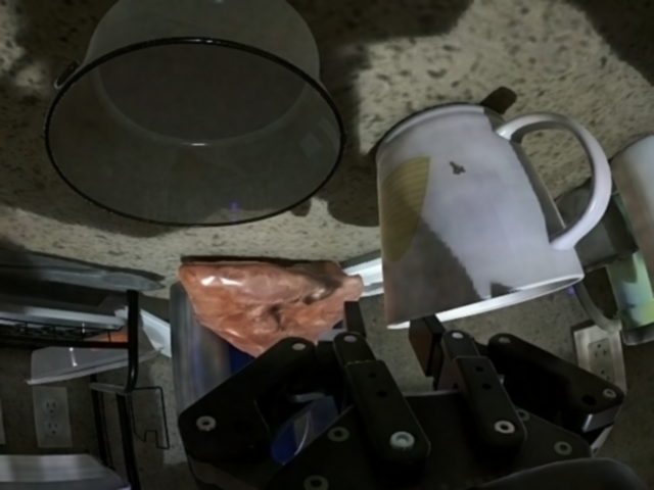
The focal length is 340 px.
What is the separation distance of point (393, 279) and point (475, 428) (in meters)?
0.088

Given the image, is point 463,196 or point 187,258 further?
point 187,258

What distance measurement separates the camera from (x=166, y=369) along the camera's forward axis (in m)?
0.635

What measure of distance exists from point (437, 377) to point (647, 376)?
1.504 ft

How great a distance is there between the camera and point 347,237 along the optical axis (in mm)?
327

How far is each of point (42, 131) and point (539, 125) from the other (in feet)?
0.783

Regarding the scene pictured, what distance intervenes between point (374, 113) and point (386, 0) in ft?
0.217

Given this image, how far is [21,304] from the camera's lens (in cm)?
26.3

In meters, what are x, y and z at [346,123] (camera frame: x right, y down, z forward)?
(0.010, -0.062, 0.164)

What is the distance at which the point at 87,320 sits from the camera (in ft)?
1.043

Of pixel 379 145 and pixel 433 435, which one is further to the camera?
pixel 379 145

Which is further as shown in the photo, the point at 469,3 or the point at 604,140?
the point at 604,140

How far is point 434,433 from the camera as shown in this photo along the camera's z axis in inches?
2.86

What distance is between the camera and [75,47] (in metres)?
0.087

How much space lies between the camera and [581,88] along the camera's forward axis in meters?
0.139

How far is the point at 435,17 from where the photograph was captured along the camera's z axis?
0.343 feet

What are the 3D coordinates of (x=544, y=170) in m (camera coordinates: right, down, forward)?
(0.180, -0.061, 0.235)
